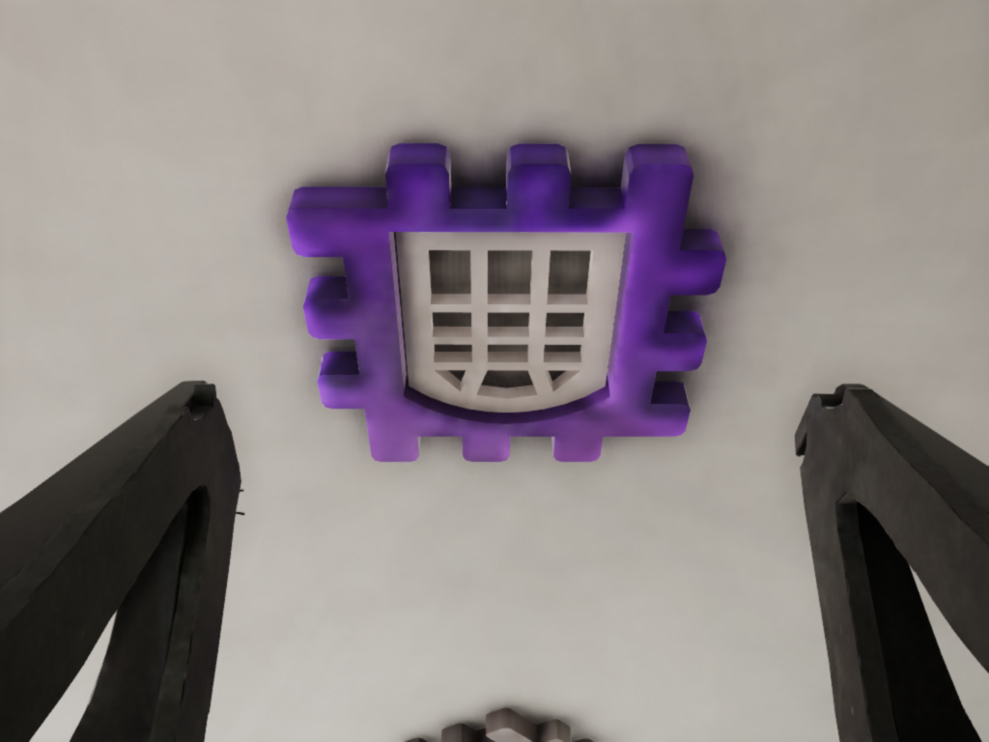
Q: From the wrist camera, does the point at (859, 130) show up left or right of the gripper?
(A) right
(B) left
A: (A)
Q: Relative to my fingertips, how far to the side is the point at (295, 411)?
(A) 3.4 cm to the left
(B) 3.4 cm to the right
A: (A)
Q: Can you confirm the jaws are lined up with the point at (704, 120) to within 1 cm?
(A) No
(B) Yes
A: (A)
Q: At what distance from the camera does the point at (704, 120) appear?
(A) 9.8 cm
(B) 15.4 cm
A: (A)
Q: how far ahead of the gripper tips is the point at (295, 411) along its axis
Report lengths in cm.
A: 1.9 cm.
